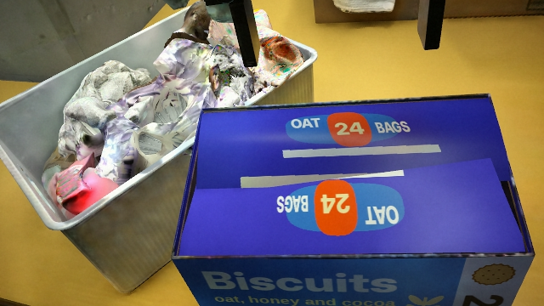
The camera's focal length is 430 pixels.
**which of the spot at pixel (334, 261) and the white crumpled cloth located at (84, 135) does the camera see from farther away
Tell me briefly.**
The white crumpled cloth located at (84, 135) lies farther out.

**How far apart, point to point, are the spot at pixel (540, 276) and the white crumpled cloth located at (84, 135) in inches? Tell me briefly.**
Around 22.6 inches, point to point.

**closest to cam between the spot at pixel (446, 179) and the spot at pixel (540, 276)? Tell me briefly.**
The spot at pixel (446, 179), by the look of it.

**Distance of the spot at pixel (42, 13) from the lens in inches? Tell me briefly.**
The camera is 32.2 inches from the spot at pixel (42, 13).

